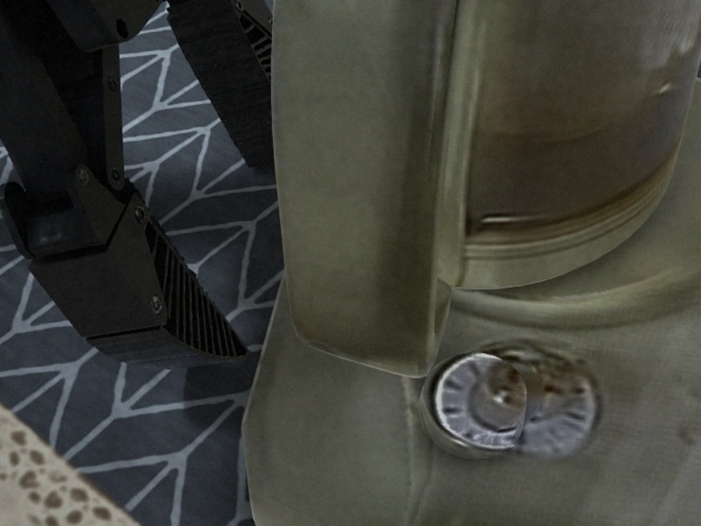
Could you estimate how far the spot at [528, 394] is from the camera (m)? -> 0.271 meters
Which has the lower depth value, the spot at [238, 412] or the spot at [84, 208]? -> the spot at [84, 208]
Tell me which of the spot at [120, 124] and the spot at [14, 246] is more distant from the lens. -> the spot at [14, 246]
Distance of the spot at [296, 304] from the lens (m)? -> 0.224 meters
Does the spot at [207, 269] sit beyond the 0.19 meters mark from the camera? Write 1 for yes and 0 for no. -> 1
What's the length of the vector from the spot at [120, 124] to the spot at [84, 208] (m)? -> 0.031 meters
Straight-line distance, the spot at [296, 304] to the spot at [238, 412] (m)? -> 0.091 meters
